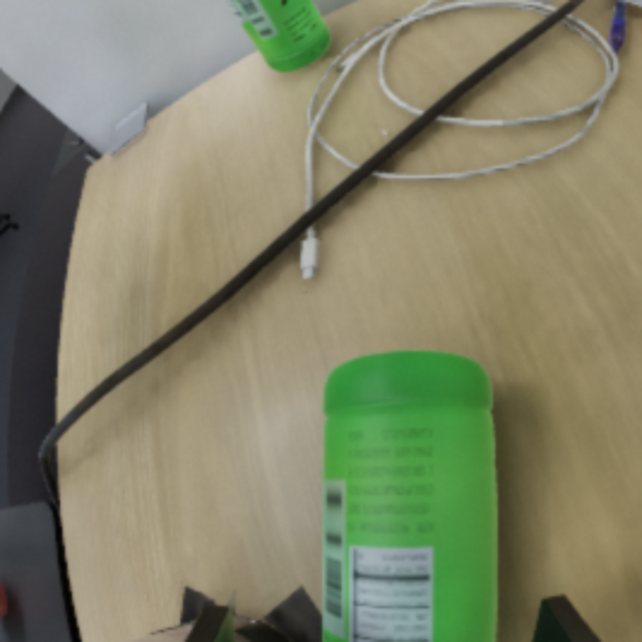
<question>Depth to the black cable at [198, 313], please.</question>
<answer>25.5 centimeters</answer>
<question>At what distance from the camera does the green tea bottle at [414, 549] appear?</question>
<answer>11.5 centimeters</answer>
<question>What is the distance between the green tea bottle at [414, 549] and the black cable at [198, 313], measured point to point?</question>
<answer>18.8 centimeters</answer>
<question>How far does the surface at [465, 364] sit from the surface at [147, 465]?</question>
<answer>21.5 centimeters</answer>
